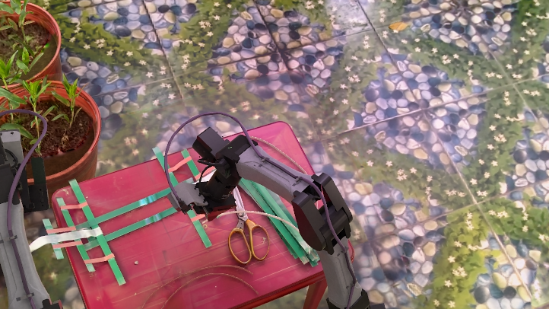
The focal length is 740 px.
Looking through the camera, the green strip at (299,253) is about one hundred eighty centimetres away.
The surface at (417,55) appears at a camera distance of two hundred eighty-three centimetres.
The direct distance between the green strip at (299,253) and the surface at (516,137) works out to one hundred twenty-five centimetres.
In camera coordinates, the surface at (244,28) has a depth of two hundred eighty-one centimetres.
The surface at (214,126) lies at a distance from the surface at (319,199) of about one hundred twenty-one centimetres.
The z-distance from the camera to the surface at (176,101) is two hundred sixty-one centimetres.
Of the surface at (214,126) and the surface at (319,199), the shallower in depth is the surface at (319,199).
